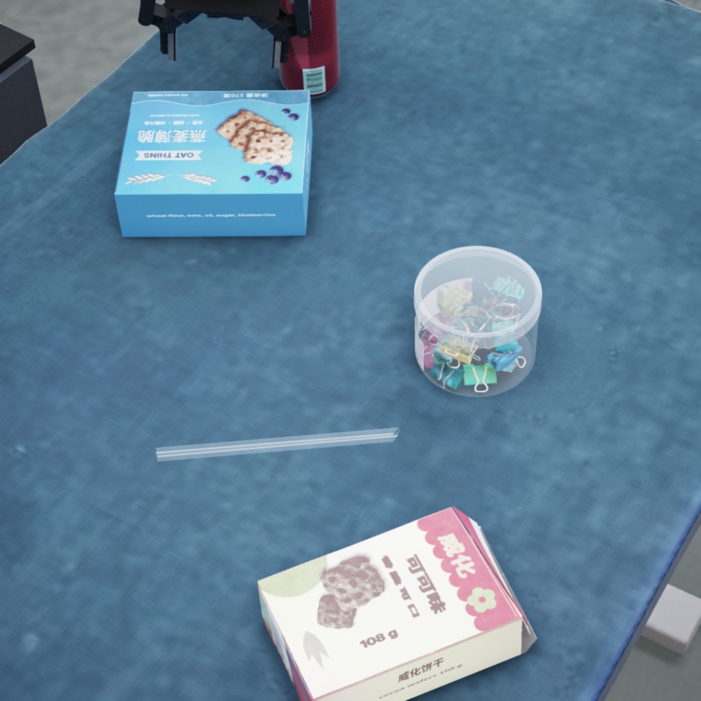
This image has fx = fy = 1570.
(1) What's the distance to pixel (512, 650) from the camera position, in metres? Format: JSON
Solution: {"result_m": 1.06}
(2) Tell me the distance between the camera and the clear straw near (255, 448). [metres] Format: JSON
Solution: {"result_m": 1.19}
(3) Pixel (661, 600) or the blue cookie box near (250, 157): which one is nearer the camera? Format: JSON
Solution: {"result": "blue cookie box near (250, 157)"}
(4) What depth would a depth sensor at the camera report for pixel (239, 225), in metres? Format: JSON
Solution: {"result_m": 1.34}
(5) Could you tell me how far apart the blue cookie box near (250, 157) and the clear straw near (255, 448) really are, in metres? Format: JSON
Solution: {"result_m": 0.29}
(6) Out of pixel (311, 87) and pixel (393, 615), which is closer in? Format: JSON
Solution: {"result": "pixel (393, 615)"}
